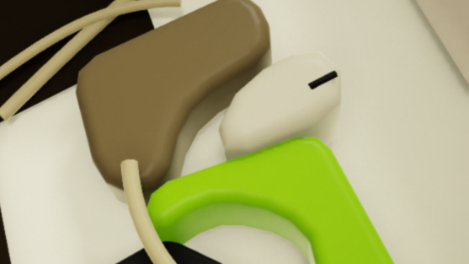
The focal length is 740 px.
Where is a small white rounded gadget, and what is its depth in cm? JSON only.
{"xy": [285, 103], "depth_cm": 16.9}
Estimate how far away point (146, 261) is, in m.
0.178
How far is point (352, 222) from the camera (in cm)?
16.0
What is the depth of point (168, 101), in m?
0.183
